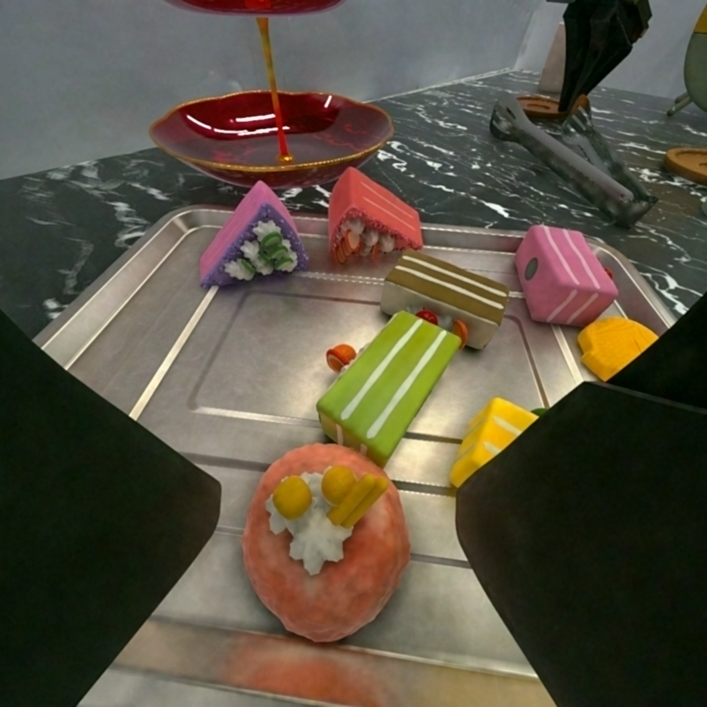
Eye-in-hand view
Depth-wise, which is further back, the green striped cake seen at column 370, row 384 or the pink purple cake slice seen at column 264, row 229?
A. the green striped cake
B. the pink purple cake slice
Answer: B. the pink purple cake slice
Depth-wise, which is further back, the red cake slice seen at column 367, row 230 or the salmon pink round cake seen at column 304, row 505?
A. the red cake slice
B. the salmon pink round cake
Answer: A. the red cake slice
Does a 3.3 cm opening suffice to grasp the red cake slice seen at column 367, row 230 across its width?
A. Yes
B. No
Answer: B. No
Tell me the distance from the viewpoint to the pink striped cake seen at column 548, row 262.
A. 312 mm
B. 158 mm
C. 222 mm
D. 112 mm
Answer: B. 158 mm
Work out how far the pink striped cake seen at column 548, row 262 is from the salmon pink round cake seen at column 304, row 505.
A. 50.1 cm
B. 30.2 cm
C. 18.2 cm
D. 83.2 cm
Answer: C. 18.2 cm
